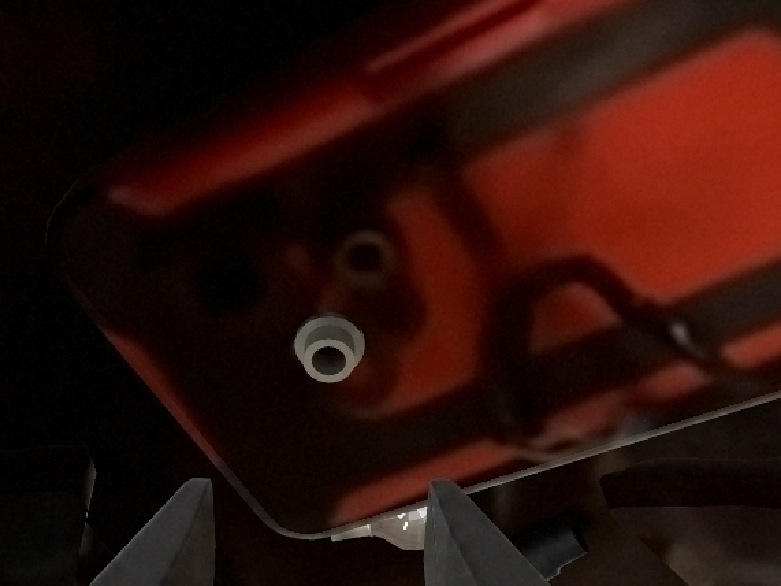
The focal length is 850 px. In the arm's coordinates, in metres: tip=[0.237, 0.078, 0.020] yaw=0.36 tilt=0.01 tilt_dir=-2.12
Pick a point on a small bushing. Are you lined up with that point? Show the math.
Small bushing: at (339, 329)
Where the gripper would land: (322, 349)
Error right in the picture ≈ 0.003 m
Error up in the picture ≈ 0.005 m
Picture right, in the arm's axes = (cos(yaw), sin(yaw)) = (cos(0.36), sin(0.36)) = (0.936, 0.352)
Picture up, in the arm's axes = (-sin(yaw), cos(yaw)) = (-0.352, 0.936)
Move = error right * picture right + error up * picture up = 0.003 * (0.936, 0.352) + 0.005 * (-0.352, 0.936) = (0.001, 0.006) m
Target = tip + move = (0.237, 0.078) + (0.001, 0.006) = (0.238, 0.084) m
Length of the move = sqrt(0.001^2 + 0.006^2) = 0.006 m
Lined up (within 0.02 m)? 0.006 < 0.02, so yes
